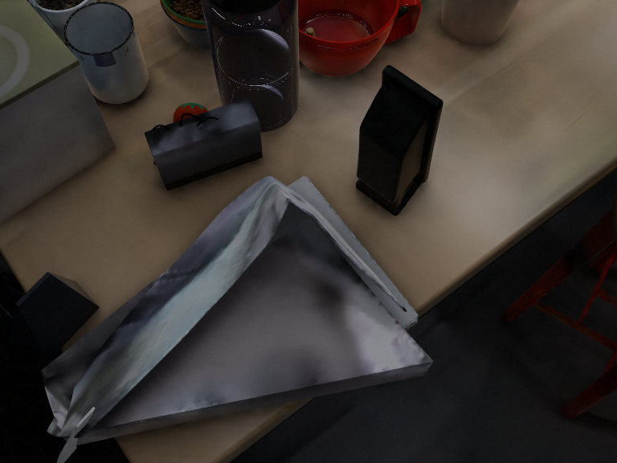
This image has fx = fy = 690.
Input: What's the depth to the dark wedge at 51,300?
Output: 62 centimetres
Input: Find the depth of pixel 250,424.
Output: 65 centimetres
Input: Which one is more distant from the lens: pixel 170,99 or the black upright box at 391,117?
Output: Pixel 170,99
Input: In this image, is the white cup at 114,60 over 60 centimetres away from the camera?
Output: Yes
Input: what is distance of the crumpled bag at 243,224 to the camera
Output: 68 centimetres
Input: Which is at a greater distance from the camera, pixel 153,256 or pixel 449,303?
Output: Pixel 449,303
